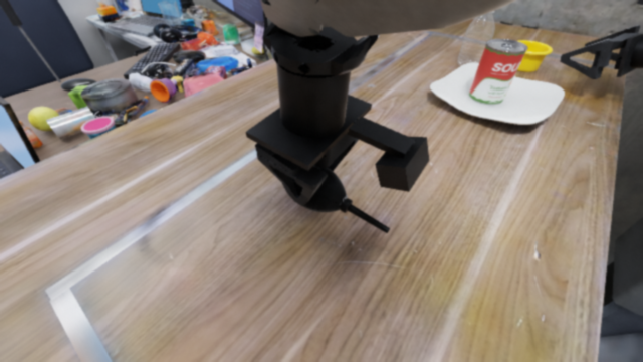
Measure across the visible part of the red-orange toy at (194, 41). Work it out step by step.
Real size ≈ 14.2 cm
Edges: (181, 46), (213, 36)
Apparent size = sqrt((213 - 181)^2 + (46 - 36)^2) = 34 px
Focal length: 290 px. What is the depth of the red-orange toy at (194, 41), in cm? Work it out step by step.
Distance from the camera = focal length * real size / apparent size = 290 * 14.2 / 34 = 121.1 cm
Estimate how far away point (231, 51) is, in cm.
118.4
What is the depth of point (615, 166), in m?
0.433
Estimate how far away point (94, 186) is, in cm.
42.6
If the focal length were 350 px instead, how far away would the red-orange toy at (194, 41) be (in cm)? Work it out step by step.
Distance from the camera = focal length * real size / apparent size = 350 * 14.2 / 34 = 146.2 cm
